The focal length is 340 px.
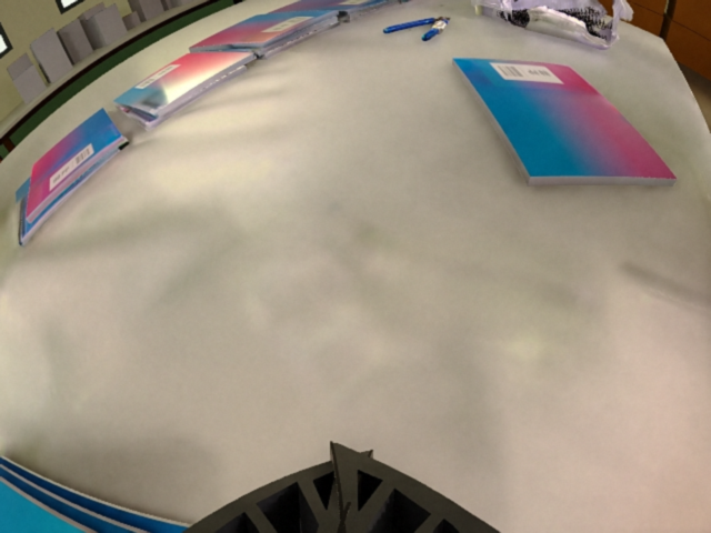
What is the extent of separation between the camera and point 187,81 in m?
0.331

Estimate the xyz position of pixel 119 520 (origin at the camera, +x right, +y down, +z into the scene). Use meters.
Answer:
(-0.105, 0.113, 0.092)

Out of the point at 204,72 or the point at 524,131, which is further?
the point at 204,72

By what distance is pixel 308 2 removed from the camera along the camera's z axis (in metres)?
0.499

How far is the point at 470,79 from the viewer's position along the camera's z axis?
0.255 meters

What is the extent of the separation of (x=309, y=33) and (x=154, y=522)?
1.724 ft

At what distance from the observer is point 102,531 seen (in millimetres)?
82

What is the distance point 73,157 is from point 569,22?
66.5 cm

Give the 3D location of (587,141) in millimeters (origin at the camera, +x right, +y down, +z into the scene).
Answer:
(170, -91, 193)

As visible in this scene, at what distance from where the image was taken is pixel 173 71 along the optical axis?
0.377 metres

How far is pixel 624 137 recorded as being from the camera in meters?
0.195

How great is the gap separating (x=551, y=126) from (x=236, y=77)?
1.130ft

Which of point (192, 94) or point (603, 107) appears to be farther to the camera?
point (192, 94)

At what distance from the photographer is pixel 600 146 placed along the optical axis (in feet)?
0.623

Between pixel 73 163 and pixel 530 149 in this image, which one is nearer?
pixel 530 149

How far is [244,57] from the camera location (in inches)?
13.55

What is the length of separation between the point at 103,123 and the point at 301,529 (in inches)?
18.83
